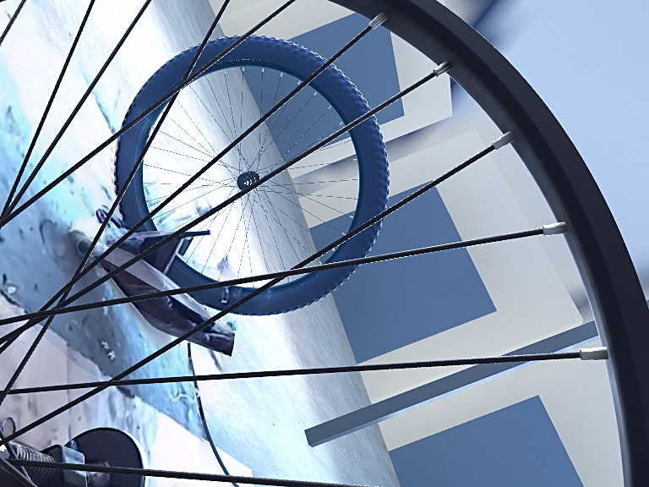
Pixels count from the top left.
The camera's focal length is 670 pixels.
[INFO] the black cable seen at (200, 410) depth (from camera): 190.2 cm.
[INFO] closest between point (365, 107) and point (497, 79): Point (497, 79).
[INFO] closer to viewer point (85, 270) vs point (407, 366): Point (407, 366).
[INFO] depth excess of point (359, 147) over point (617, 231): 153.2 cm.
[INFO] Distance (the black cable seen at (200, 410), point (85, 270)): 167.8 cm.
